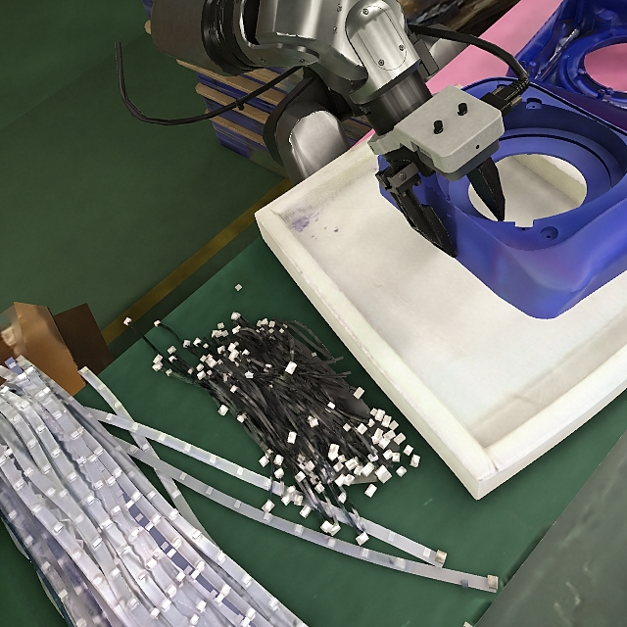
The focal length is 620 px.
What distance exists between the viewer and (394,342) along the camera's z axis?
55.6cm

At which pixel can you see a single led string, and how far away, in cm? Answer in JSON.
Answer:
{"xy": [174, 443], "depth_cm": 55.4}

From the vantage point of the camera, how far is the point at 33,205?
1.85 m

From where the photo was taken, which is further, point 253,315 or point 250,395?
point 253,315

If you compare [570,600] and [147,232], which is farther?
[147,232]

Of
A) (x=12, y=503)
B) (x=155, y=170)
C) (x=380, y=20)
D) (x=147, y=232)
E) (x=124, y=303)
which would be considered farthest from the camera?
(x=155, y=170)

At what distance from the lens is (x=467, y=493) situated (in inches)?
19.41

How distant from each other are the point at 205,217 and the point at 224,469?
4.162ft

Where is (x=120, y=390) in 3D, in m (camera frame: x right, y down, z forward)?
(-0.187, 0.074, 0.596)

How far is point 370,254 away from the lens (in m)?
0.61

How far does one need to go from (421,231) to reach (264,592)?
0.30 m

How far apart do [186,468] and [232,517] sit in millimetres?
63

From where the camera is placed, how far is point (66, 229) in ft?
5.83

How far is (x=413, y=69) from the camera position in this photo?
0.43 meters

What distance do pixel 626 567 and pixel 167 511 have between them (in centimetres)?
36.0

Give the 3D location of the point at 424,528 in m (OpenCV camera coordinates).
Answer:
(0.087, 0.169, 0.484)

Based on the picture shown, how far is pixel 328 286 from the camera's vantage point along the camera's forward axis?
57.0cm

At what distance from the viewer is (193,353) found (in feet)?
1.97
